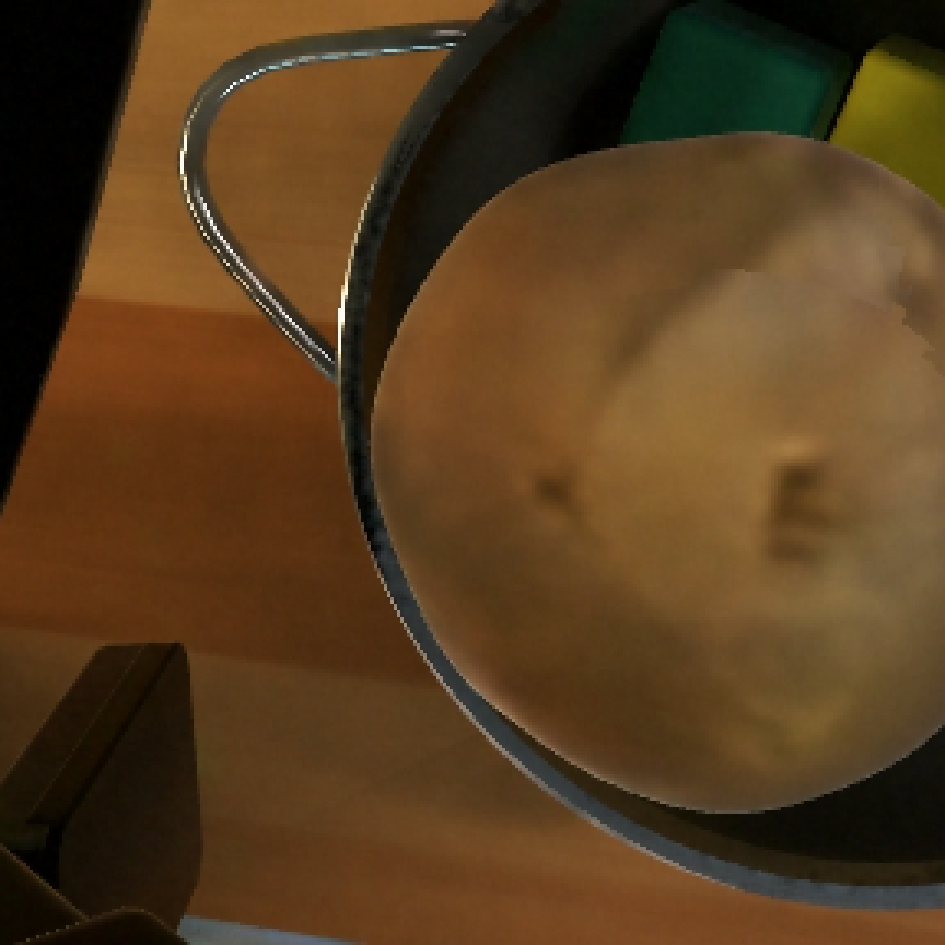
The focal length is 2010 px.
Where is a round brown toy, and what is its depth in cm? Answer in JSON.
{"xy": [746, 375], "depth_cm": 21.2}
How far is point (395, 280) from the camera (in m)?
0.253
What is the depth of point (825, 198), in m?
0.218
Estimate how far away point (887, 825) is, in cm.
27.0
